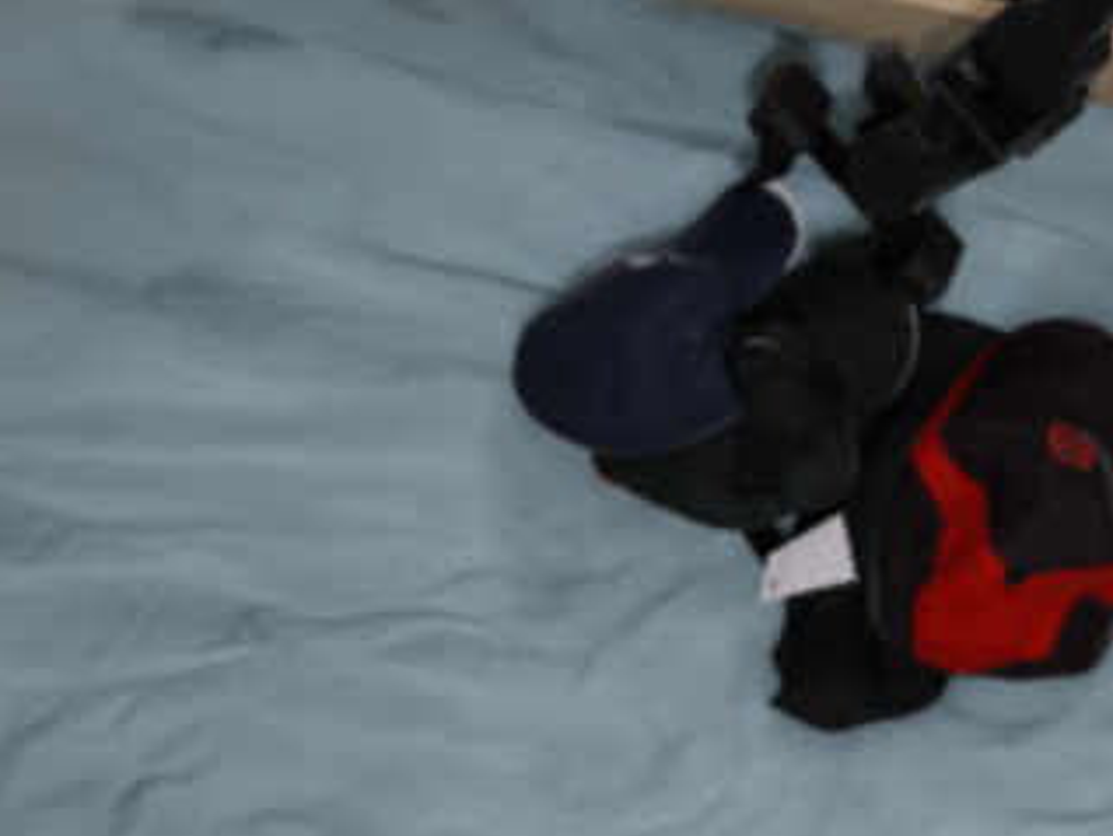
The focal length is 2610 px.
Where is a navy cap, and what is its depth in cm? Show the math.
Position in the image: (663, 302)
Endpoints: (542, 426), (794, 258)
Span in the image = sqrt((794 - 542)^2 + (426 - 258)^2) = 303 px
Physical span ≈ 21.0 cm
Depth = focal length * physical span / span in the image = 2610 * 21.0 / 303 = 180.9 cm
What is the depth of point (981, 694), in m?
1.90
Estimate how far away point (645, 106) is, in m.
1.93
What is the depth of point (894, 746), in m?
1.90
